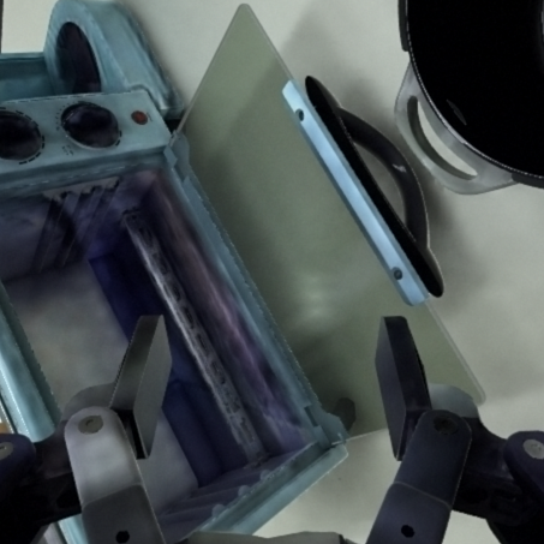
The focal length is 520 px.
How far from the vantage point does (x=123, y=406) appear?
0.417ft

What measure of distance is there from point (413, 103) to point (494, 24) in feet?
0.184

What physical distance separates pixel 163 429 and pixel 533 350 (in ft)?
1.064

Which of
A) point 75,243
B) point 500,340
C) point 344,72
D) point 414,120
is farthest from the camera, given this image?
point 75,243

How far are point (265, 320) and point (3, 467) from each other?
0.256 meters

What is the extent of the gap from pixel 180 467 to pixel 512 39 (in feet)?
1.343

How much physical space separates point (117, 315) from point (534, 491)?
0.446 metres

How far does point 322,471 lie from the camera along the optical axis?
34.2 cm

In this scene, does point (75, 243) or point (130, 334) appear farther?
point (130, 334)

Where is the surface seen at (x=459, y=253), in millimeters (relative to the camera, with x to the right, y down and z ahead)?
(102, -10, 280)

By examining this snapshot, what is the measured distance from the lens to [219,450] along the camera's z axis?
486 mm

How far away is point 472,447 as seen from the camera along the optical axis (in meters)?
0.119

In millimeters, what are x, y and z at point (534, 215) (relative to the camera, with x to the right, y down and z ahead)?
(125, -27, 243)

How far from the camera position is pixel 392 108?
283 millimetres

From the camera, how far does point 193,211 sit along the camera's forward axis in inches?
15.45

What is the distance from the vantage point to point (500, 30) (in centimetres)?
21.0

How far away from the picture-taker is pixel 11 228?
1.251 feet

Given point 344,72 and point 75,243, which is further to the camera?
point 75,243

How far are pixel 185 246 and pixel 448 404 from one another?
12.53 inches

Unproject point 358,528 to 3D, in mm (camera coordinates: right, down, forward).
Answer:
(72, 212, 431)

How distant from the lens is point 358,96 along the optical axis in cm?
29.7

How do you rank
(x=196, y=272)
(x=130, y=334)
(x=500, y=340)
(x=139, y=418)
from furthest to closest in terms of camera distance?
1. (x=130, y=334)
2. (x=196, y=272)
3. (x=500, y=340)
4. (x=139, y=418)
